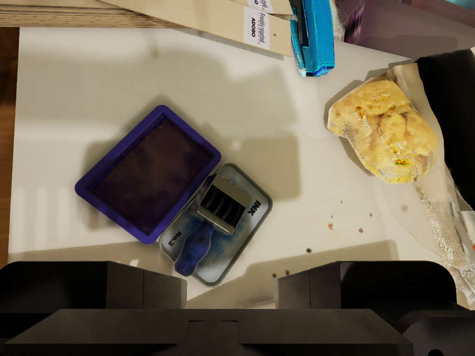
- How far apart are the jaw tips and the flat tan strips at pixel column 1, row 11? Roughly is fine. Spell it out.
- eleven inches
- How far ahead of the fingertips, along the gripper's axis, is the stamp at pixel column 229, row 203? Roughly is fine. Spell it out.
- four inches
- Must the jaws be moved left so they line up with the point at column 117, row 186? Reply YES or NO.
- YES
